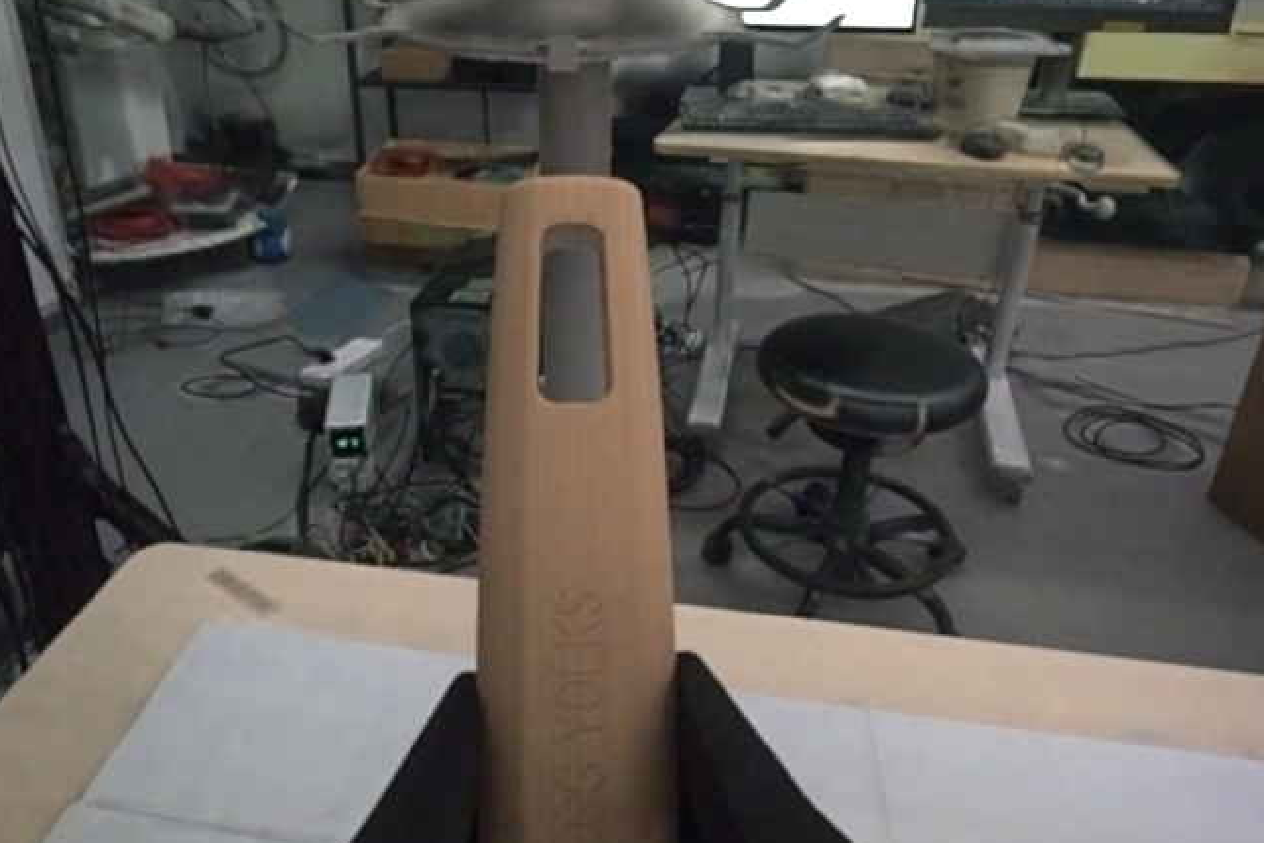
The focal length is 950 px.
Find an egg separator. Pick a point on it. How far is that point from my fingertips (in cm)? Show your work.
Where the fingertips would meet: at (575, 698), depth ≈ 11.6 cm
Egg separator: at (579, 629), depth ≈ 10.4 cm
Ahead = object depth - fingertip depth = 10.4 - 11.6 = -1.2 cm
Right of the fingertips ≈ 0.0 cm
Down from the fingertips ≈ -1.2 cm
Distance = √(ahead² + right² + down²) = √((-1.2)² + 0.0² + (-1.2)²) = 1.7 cm
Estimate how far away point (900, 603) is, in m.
1.50
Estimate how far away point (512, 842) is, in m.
0.10
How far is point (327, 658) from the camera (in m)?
0.56
